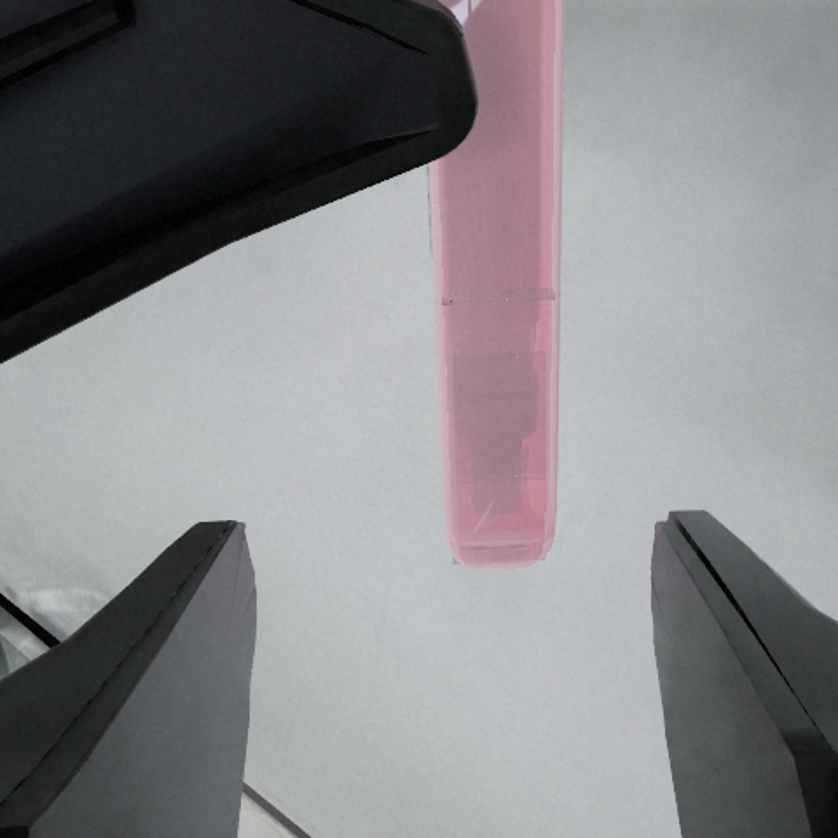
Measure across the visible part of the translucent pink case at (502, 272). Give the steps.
Physical size ≈ 1.4 cm
Edges: (433, 272), (560, 273)
Size in the image = √((560 − 433)² + (273 − 272)²) = 127 px
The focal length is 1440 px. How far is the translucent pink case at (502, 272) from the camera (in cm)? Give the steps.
Distance from the camera = focal length × physical size ÷ size in the image = 1440 × 1.4 ÷ 127 = 15.9 cm
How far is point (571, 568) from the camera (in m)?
0.36
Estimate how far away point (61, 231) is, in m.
0.14
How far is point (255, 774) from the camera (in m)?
0.49
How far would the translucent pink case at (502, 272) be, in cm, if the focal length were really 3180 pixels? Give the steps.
Distance from the camera = focal length × physical size ÷ size in the image = 3180 × 1.4 ÷ 127 = 35.1 cm
